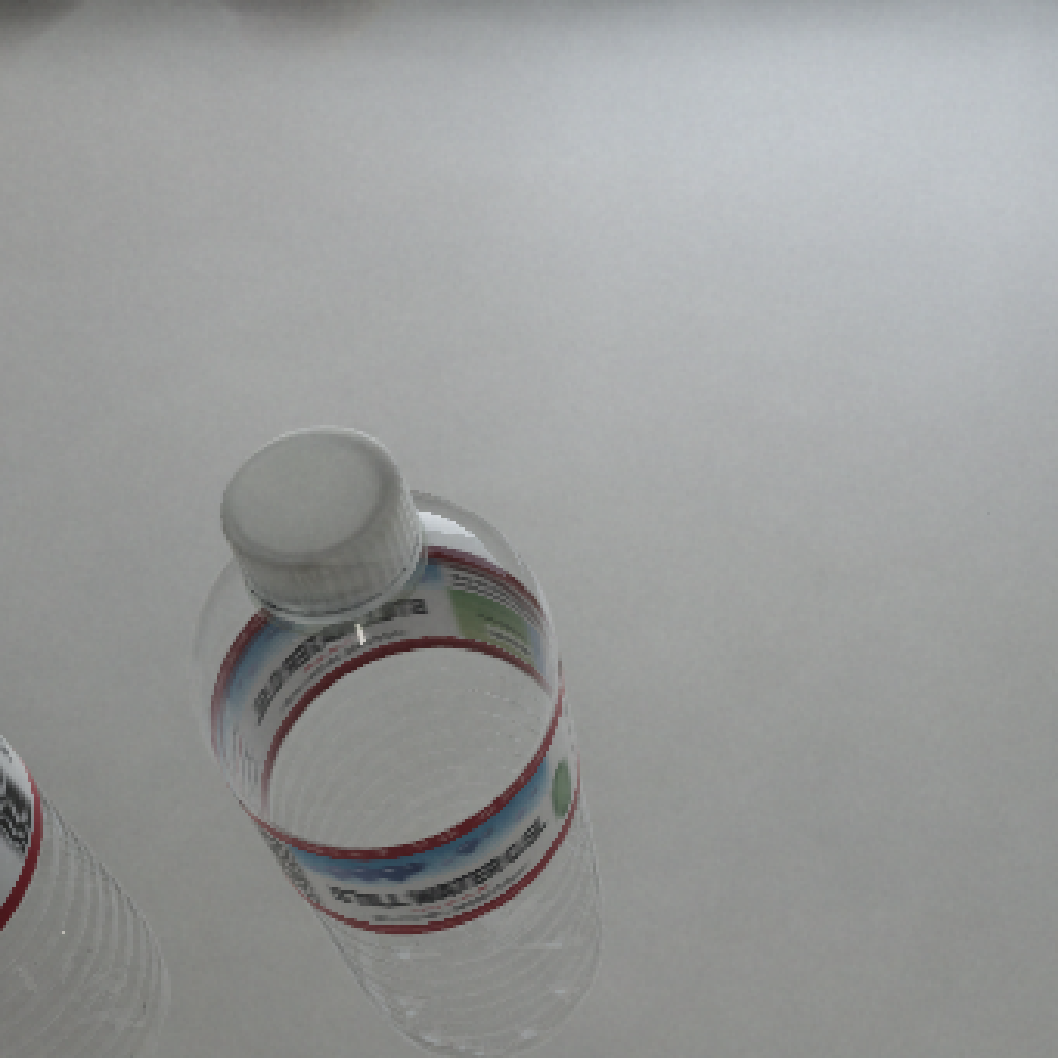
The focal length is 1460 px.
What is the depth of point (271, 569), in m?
0.215
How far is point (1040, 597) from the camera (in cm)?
44.3
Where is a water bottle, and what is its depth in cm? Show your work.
Pixel: (429, 888)
Opposite edges: (267, 845), (573, 734)
Span in the image = √((573 − 267)² + (845 − 734)²) = 326 px
Actual span ≈ 5.8 cm
Distance = focal length × actual span / span in the image = 1460 × 5.8 / 326 = 26.0 cm
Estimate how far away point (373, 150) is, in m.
0.574
